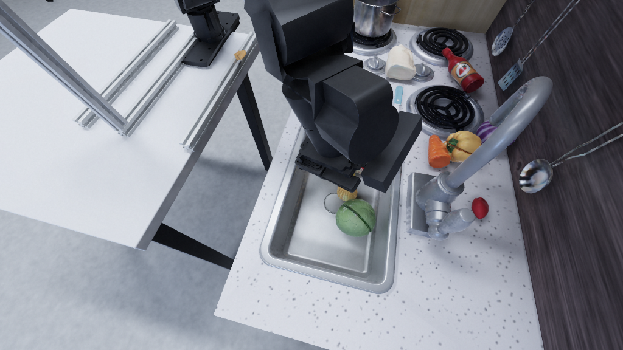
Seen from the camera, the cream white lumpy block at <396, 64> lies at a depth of forty-five centimetres.
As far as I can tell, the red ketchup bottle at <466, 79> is forty-four centimetres from the camera.
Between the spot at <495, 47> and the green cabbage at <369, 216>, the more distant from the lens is the spot at <495, 47>.
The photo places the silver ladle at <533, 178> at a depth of thirty-two centimetres.
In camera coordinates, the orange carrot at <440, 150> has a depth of thirty-six centimetres.
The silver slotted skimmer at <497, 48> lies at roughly forty-seven centimetres from the camera.
